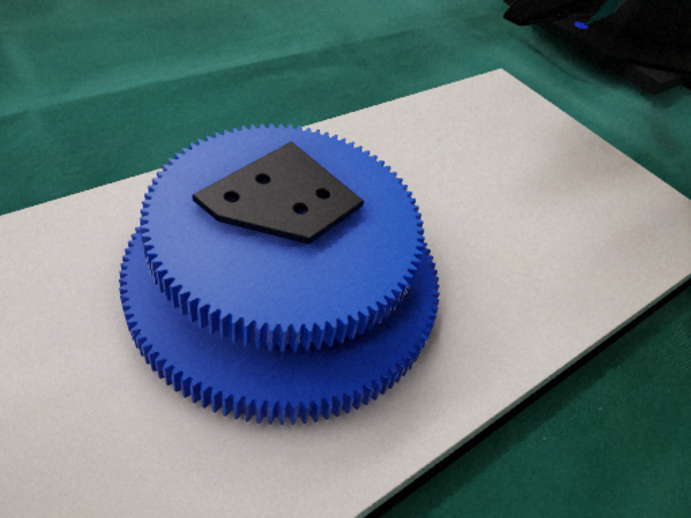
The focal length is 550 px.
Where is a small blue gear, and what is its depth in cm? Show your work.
Location: (254, 265)
Edge pixels: (140, 214), (420, 261)
Apparent size = √((420 - 140)² + (261 - 214)²) = 284 px
Real size ≈ 11.6 cm
Distance = focal length × real size / apparent size = 550 × 11.6 / 284 = 22.5 cm
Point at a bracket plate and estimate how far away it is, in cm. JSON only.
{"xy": [278, 201], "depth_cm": 23.2}
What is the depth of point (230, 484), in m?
0.207
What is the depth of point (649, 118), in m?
0.465
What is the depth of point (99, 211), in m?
0.289
